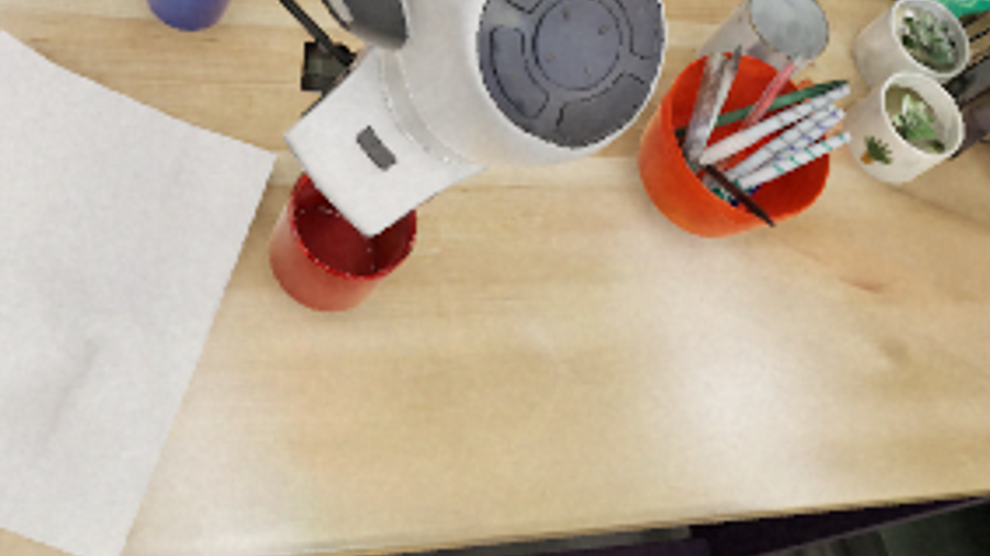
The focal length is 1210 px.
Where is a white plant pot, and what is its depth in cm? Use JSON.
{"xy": [900, 26], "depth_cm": 106.3}
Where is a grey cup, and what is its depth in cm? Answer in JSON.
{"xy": [792, 12], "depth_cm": 98.8}
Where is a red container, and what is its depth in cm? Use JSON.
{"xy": [676, 180], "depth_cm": 89.7}
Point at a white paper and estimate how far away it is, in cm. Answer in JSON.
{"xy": [71, 204], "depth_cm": 80.2}
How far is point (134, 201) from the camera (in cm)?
81.6
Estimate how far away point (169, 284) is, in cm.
80.2
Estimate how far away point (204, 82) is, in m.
0.873
